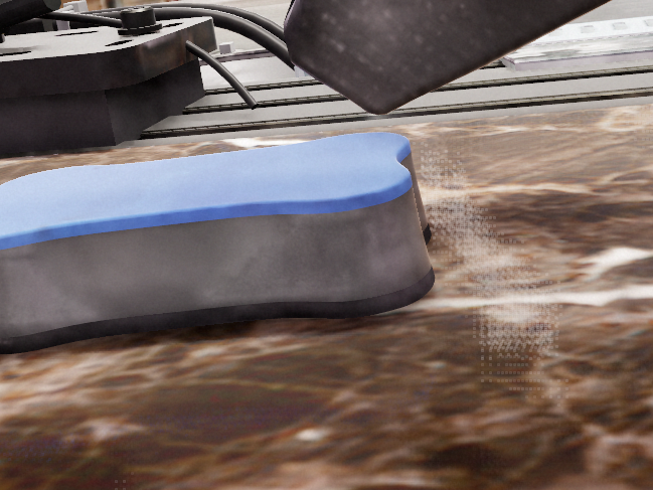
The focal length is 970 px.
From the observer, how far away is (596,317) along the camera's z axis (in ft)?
0.409

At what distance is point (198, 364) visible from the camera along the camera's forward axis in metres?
0.129

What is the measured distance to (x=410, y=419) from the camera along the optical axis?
0.107 m

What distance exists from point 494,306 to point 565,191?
0.052 meters

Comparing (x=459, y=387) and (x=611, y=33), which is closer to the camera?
(x=459, y=387)

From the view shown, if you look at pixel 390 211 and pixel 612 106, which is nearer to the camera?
pixel 390 211

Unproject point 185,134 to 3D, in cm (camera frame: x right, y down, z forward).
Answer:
(-4.1, -3.2, 28.3)

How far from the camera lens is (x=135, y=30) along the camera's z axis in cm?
28.8

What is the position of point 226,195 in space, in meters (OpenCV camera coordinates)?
(-0.014, -0.007, 0.141)

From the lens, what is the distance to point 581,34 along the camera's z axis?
12.79 inches

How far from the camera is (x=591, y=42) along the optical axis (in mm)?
312

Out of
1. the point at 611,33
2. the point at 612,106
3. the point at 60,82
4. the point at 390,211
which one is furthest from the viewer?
the point at 611,33

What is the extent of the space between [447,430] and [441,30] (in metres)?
0.042

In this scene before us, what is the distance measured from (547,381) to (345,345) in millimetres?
29

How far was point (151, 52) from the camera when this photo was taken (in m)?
0.275

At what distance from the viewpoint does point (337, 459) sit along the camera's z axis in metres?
0.102

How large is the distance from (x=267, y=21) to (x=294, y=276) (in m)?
0.248
